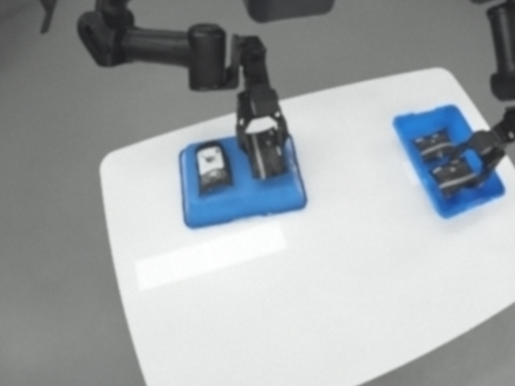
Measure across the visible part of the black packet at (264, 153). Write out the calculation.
Actual size ≈ 7.8 cm
Endpoints: (248, 158), (280, 149)
Apparent size = sqrt((280 - 248)^2 + (158 - 149)^2) = 33 px
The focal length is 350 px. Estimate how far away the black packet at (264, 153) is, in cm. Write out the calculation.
Depth = focal length * actual size / apparent size = 350 * 7.8 / 33 = 82.7 cm
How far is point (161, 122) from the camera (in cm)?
183.5
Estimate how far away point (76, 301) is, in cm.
139.7
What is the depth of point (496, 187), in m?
0.906
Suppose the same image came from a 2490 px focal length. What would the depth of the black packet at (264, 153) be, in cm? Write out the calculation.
Depth = focal length * actual size / apparent size = 2490 * 7.8 / 33 = 588.5 cm
